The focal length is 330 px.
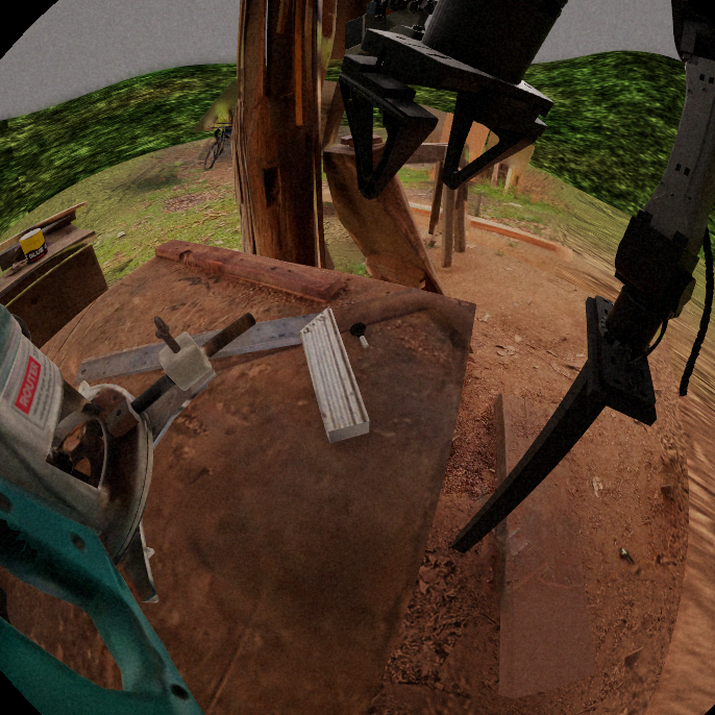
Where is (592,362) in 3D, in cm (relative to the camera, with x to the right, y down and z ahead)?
(24.7, 0.4, 28.8)

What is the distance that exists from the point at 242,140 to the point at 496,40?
0.855 m

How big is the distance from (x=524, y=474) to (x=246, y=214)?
974 mm

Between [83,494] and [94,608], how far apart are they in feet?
0.209

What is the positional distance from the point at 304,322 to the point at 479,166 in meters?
0.212

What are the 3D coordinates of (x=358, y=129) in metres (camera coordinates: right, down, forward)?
(-0.001, -0.128, 0.157)

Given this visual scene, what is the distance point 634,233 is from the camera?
22.4cm

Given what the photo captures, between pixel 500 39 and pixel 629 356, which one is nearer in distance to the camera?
pixel 500 39

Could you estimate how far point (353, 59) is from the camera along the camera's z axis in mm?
118

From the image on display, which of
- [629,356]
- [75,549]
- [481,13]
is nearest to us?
[481,13]

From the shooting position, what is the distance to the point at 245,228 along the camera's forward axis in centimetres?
94.5

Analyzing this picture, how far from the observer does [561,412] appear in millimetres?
405

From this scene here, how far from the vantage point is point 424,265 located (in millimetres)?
975

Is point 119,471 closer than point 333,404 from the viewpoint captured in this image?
Yes

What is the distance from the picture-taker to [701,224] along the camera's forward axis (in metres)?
0.166

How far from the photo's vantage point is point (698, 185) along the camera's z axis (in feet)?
0.478

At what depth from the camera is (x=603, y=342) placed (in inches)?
11.75
